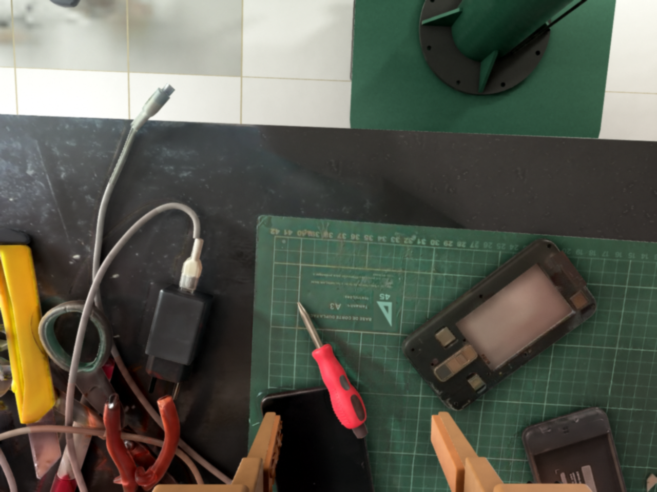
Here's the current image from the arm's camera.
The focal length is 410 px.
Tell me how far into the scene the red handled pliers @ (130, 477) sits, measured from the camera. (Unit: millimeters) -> 305 millimeters
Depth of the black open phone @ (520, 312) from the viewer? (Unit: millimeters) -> 316 millimeters
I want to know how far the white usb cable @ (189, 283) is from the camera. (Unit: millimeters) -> 303 millimeters
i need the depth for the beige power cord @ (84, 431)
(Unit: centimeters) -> 29.3 centimeters
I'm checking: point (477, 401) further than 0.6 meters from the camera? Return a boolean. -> false
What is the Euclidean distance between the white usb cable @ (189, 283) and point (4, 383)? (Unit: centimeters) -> 15.2 centimeters
